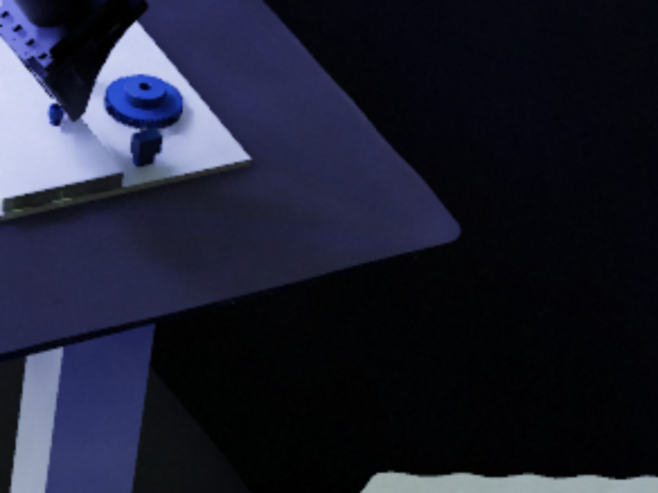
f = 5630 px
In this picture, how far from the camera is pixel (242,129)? about 4.44 m
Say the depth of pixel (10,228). about 4.30 m
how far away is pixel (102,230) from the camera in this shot about 4.31 m
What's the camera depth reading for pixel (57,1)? about 4.26 m
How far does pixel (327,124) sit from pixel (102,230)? about 0.24 m
